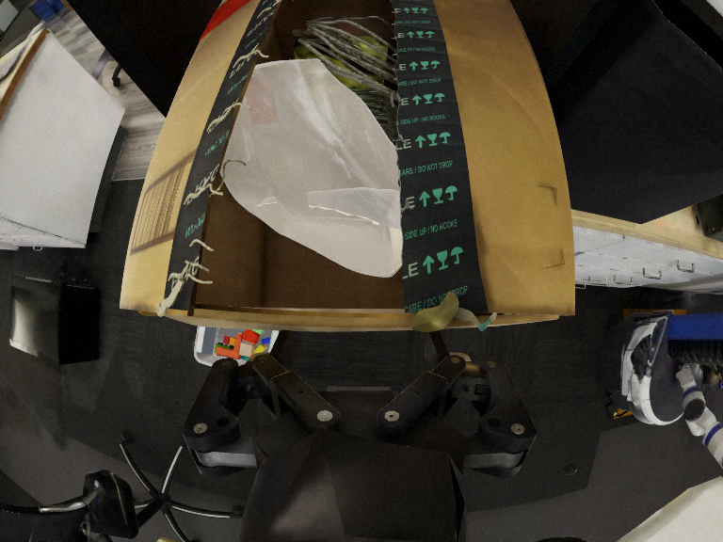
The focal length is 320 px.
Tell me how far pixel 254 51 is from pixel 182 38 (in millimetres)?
226

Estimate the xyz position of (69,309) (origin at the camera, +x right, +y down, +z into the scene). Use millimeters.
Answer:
(-1336, 174, 1016)

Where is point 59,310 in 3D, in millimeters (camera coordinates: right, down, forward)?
(-1334, 173, 953)

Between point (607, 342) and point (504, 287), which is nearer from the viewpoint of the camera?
point (504, 287)

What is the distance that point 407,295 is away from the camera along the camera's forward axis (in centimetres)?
13.4

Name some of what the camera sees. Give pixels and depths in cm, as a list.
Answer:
- office chair (112, 494): 65.9 cm
- coil (315, 29): 22.8 cm
- black box (67, 326): 99.4 cm
- counter drawer (587, 257): 67.1 cm

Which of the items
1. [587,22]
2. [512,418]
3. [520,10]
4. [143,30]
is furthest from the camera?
[520,10]

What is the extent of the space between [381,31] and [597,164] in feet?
1.080

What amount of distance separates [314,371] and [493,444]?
1.204 m

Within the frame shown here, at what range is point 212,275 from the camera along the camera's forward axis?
0.251m

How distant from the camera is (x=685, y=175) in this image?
8.66 inches

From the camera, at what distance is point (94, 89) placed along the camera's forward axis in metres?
1.006

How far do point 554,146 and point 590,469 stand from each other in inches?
74.48

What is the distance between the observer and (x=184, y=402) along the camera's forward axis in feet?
3.927

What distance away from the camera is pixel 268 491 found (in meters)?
0.068

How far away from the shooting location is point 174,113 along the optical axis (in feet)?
0.529

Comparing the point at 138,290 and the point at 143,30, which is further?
the point at 143,30

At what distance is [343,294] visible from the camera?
371 millimetres
